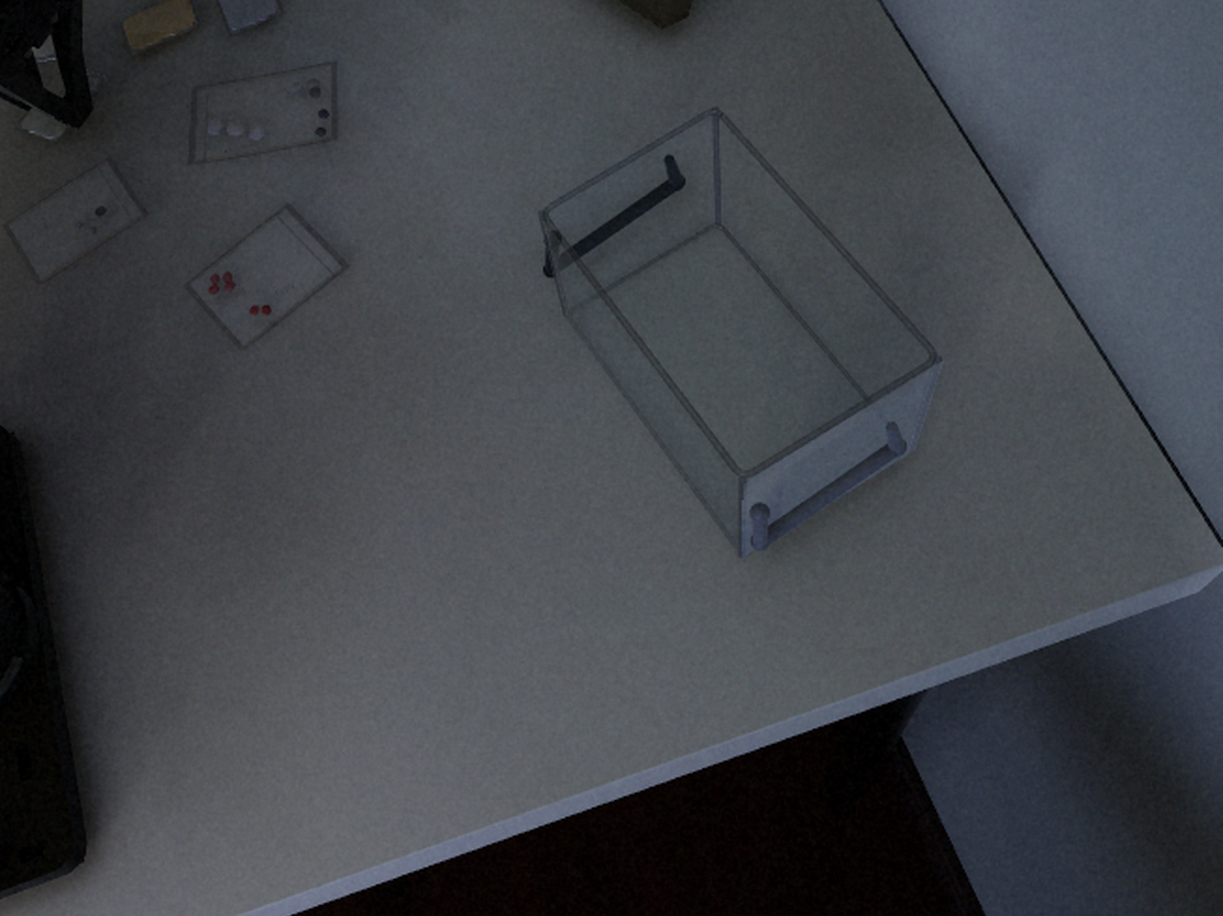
### What's the span of the clear packet at (311, 96) along its longest direction? (Unit: centimeters)
7.5 centimetres

### What's the span of the clear plastic box at (778, 413) along its longest direction? (Unit: centimeters)
15.1 centimetres

### Looking at the picture, what's the actual width of the clear plastic box at (778, 413)? (Unit: centimeters)
10.1 centimetres

### How far is it from the clear plastic box at (778, 413) over to the clear packet at (311, 96)? (Unit: centimeters)
27.8 centimetres

